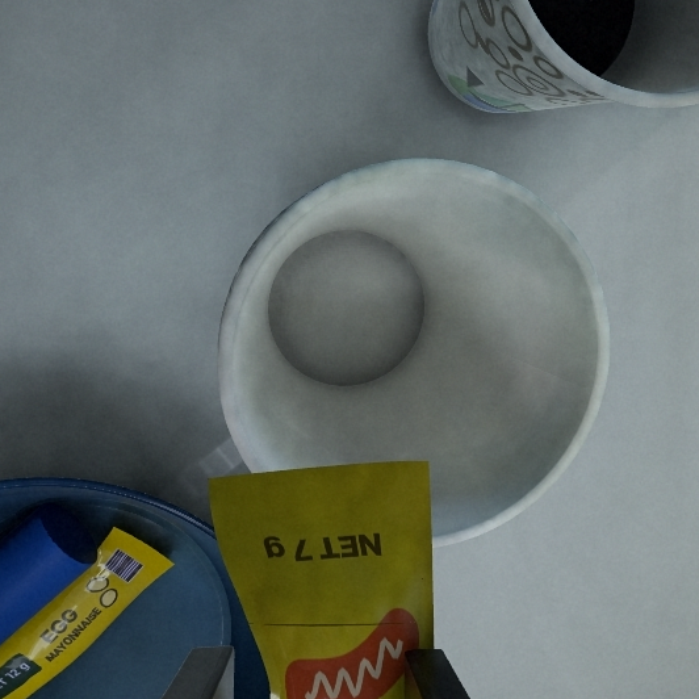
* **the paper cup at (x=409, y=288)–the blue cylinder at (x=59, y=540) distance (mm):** 158
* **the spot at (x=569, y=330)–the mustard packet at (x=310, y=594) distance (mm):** 95
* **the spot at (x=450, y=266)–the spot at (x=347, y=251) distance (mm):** 45
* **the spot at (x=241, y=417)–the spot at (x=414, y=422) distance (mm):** 84
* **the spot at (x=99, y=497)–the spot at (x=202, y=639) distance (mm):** 78
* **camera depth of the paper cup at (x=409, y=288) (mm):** 268
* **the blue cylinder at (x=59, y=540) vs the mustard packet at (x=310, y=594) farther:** blue cylinder
